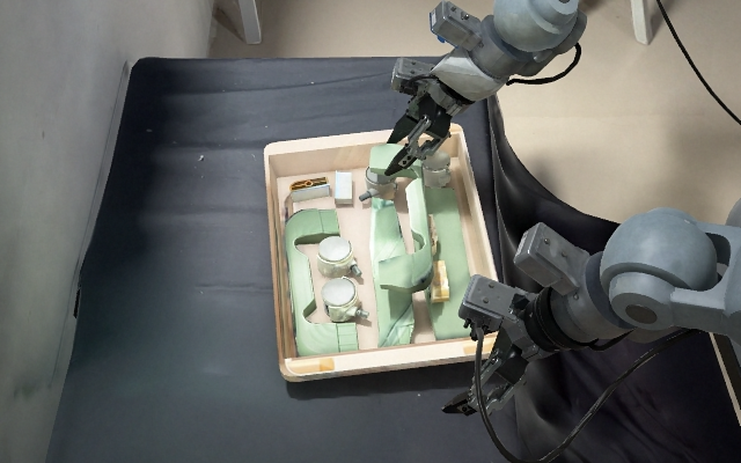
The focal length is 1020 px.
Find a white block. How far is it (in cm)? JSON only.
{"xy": [346, 189], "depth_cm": 143.7}
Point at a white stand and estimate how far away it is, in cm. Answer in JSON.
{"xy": [249, 9], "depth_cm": 227.5}
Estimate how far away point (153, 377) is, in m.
1.26
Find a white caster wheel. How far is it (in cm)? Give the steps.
Location: (331, 248)
Opposite edges: (317, 258), (354, 255)
Size in pixels = sqrt((354 - 317)^2 + (258 - 255)^2) = 37 px
True size: about 4.9 cm
Distance from the camera = focal length * true size / size in pixels = 1020 * 4.9 / 37 = 135.1 cm
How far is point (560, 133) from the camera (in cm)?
211.4
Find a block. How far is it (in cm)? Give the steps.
Location: (313, 184)
Opposite edges: (290, 192), (329, 185)
Size in pixels = sqrt((329 - 290)^2 + (192 - 185)^2) = 40 px
True size: about 5.6 cm
Distance from the camera = focal length * true size / size in pixels = 1020 * 5.6 / 40 = 142.8 cm
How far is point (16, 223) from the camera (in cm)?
116.9
